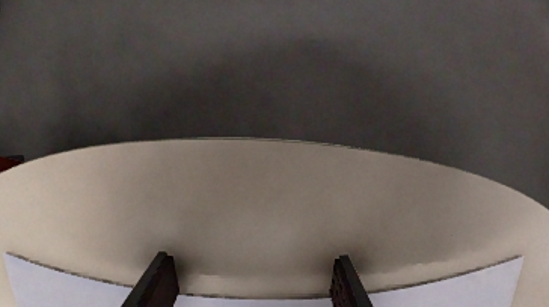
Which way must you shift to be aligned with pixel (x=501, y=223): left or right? right
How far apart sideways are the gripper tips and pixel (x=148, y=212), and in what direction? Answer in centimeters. 4.2 left
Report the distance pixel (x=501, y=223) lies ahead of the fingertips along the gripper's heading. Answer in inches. 0.2
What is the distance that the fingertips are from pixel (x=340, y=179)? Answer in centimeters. 5.3
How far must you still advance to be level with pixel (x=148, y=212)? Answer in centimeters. 0.6
